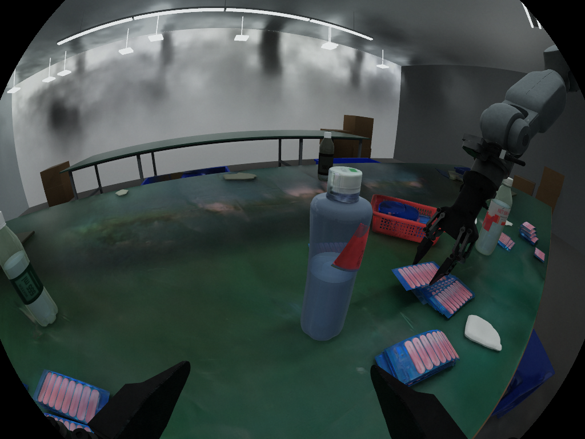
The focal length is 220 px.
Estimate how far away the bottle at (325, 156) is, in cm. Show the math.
Actual size ≈ 19.3 cm
Edge pixels: (324, 181), (327, 136)
Size in the image = sqrt((327 - 324)^2 + (181 - 136)^2) = 45 px
Depth = focal length * actual size / size in the image = 220 * 19.3 / 45 = 94.4 cm
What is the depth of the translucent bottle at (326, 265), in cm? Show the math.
Actual size ≈ 5.6 cm
Edge pixels: (307, 264), (359, 269)
Size in the image = sqrt((359 - 307)^2 + (269 - 264)^2) = 52 px
Depth = focal length * actual size / size in the image = 220 * 5.6 / 52 = 23.7 cm
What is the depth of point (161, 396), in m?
0.053
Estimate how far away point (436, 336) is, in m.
0.220
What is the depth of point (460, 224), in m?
0.284
